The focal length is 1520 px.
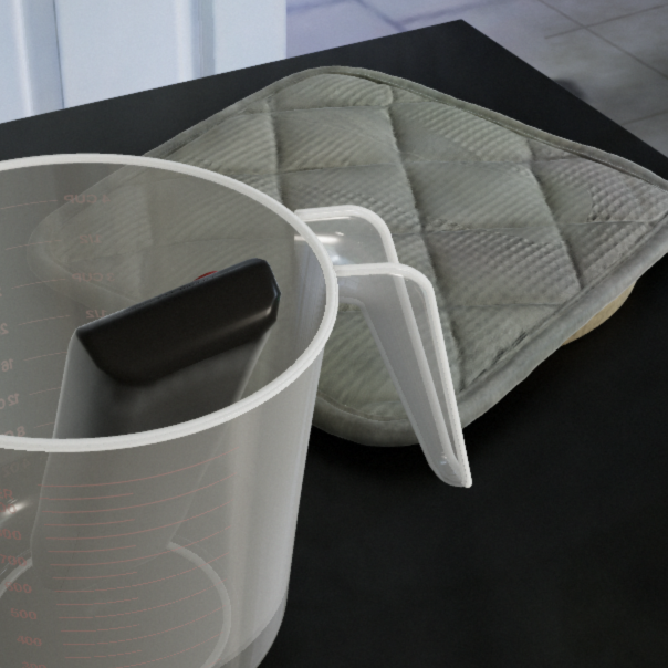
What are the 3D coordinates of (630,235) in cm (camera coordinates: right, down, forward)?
(11.6, -3.9, 59.6)

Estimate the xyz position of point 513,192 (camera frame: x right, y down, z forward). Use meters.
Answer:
(0.073, -0.057, 0.620)

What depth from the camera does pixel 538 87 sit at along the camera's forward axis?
0.74 meters

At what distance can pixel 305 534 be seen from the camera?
482 millimetres

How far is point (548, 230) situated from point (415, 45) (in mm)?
217

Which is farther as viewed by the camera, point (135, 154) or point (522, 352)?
point (135, 154)

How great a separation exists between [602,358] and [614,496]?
0.08 metres

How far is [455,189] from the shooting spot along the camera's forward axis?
2.040 feet

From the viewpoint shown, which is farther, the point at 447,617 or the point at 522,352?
the point at 522,352

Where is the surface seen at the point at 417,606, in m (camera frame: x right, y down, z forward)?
(0.025, 0.082, 0.458)

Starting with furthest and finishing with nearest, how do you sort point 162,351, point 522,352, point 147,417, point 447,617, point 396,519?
point 522,352
point 396,519
point 447,617
point 147,417
point 162,351

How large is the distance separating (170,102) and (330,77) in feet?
0.27

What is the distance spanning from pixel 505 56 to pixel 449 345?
0.919 feet

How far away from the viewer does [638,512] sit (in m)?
0.49

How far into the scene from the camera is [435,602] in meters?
0.46

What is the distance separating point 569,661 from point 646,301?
0.636 feet

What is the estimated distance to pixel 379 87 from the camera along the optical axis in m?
0.69

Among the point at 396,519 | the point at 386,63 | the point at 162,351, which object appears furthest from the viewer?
the point at 386,63

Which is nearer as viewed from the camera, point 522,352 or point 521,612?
point 521,612

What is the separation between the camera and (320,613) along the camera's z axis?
45.5 cm

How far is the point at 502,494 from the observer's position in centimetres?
50.0

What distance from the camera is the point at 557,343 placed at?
547mm

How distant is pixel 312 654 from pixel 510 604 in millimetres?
63
